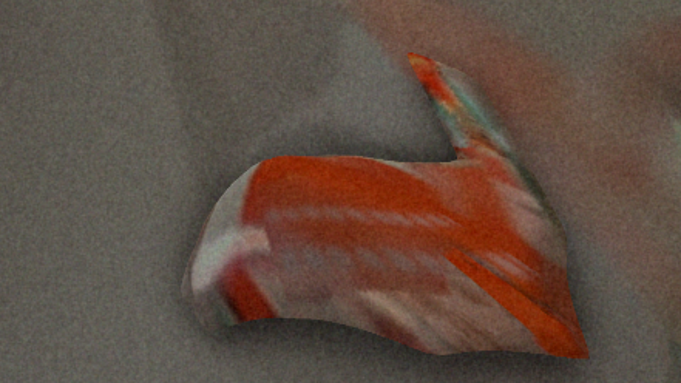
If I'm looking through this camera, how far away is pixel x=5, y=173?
307 mm
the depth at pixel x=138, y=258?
299 mm
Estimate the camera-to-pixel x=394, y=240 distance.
279 mm
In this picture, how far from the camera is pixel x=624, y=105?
324 mm
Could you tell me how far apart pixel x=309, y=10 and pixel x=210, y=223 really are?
76 mm
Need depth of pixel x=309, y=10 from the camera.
332 mm
